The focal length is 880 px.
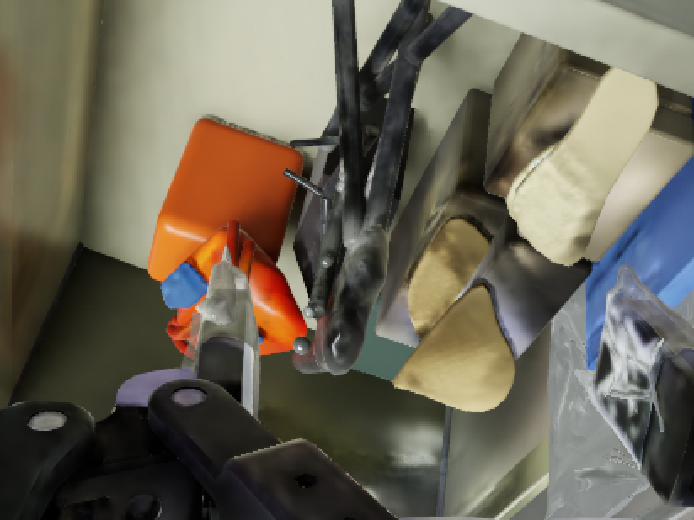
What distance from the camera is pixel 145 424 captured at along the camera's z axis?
0.398ft

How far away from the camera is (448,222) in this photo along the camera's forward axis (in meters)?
0.468

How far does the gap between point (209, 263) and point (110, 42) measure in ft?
0.512

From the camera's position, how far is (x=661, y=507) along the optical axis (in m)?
0.370

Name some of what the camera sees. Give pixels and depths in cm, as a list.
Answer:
- small black tripod (357, 206): 35.8 cm

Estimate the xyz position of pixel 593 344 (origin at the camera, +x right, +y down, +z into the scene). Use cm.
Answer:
(12.2, 4.3, 44.0)

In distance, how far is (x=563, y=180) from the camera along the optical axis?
0.406 metres

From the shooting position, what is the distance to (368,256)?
32.7 cm

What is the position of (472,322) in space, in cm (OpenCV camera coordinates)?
(6.8, 3.5, 48.1)

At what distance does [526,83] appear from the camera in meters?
0.449

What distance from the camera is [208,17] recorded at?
20.34 inches

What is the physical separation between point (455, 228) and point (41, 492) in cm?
38.3

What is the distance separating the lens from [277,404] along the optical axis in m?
0.645
